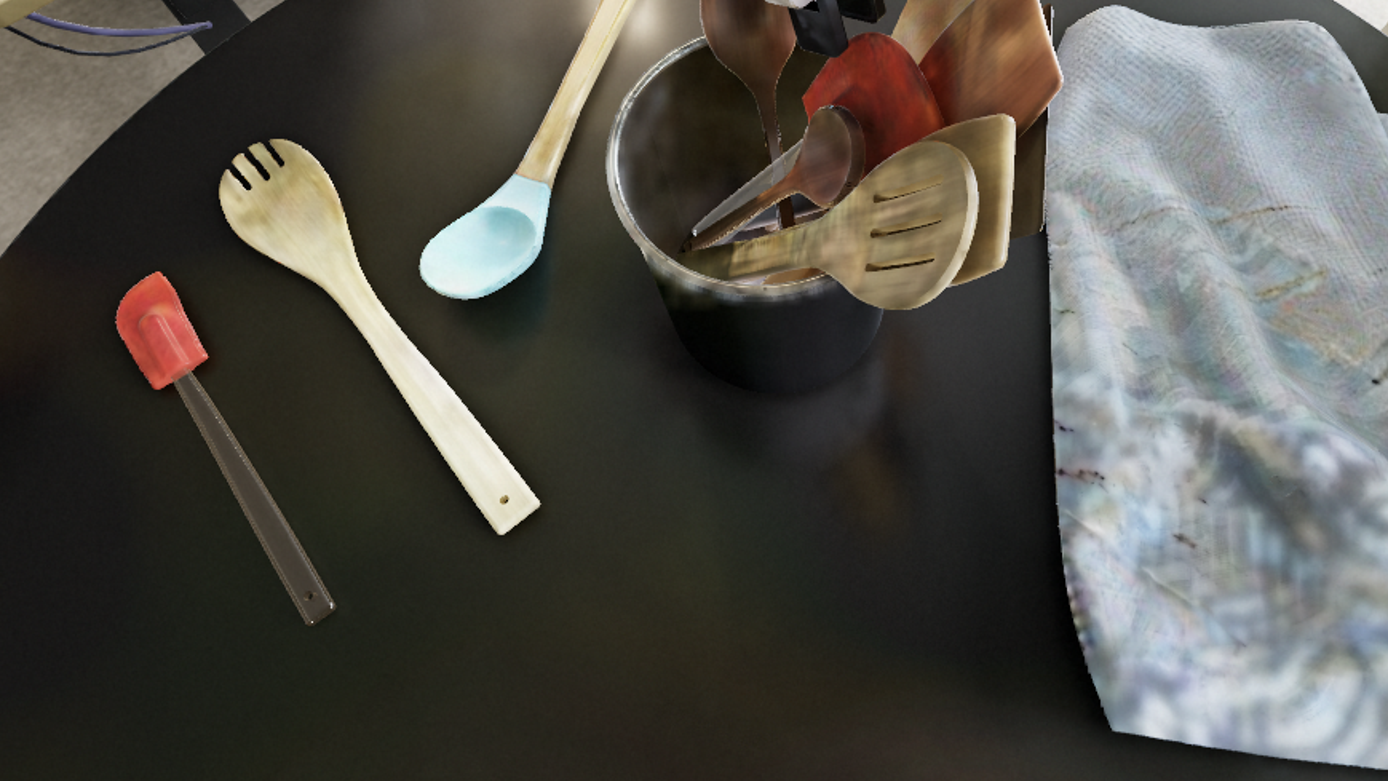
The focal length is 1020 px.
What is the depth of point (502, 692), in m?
0.519
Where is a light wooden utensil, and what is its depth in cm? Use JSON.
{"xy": [273, 221], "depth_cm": 62.2}
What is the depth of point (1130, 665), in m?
0.508
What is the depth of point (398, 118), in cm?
65.9
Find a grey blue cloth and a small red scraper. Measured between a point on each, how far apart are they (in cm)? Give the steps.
Grey blue cloth: pixel (1280, 230), depth: about 60.8 cm
Small red scraper: pixel (139, 318), depth: about 59.3 cm
Difference across the image: about 67.1 cm
Depth difference = 60.8 - 59.3 = 1.5 cm
Total distance = sqrt(difference across the image^2 + depth difference^2) = sqrt(67.1^2 + 1.5^2) = 67.1 cm
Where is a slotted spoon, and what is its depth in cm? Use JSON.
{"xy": [848, 251], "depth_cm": 41.1}
